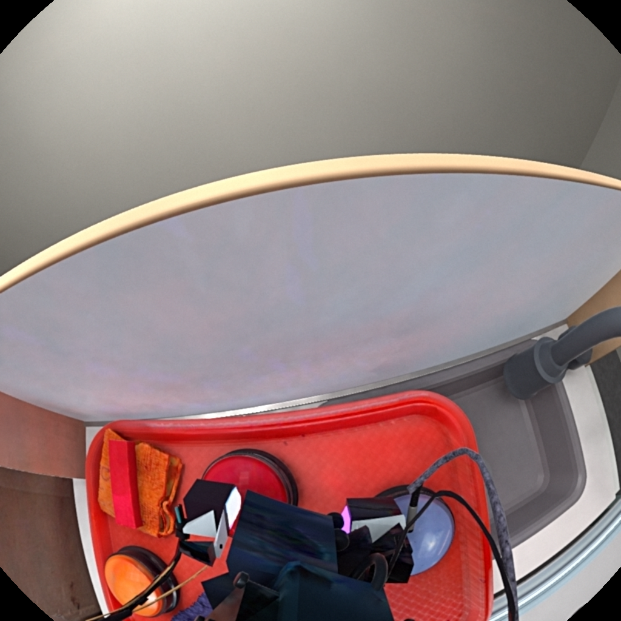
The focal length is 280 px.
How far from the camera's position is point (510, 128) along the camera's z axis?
0.756m

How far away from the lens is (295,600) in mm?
32

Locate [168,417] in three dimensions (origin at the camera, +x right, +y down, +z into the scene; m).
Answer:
(-0.143, 0.108, 0.240)

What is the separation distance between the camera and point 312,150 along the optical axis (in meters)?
0.818

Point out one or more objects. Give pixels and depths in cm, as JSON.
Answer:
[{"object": "red block", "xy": [128, 500], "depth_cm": 16.6}, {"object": "orange folded cloth", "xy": [160, 465], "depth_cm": 19.5}]

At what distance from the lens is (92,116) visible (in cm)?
49.2

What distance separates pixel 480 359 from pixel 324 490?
0.199 m

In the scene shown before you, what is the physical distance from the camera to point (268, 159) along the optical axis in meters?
0.819

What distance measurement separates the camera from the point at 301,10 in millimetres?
405

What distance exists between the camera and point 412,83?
24.53 inches

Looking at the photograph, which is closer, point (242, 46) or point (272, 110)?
point (242, 46)

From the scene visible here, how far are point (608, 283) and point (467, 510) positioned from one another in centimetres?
28.7

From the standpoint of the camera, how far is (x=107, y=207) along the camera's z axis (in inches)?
30.89

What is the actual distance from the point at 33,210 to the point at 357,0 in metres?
1.299

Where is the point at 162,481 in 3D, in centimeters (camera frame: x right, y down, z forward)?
(-13.0, 15.1, 18.8)

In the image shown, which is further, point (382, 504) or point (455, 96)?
point (455, 96)

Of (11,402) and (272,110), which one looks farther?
(272,110)

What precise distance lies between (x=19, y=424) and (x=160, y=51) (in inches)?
32.88
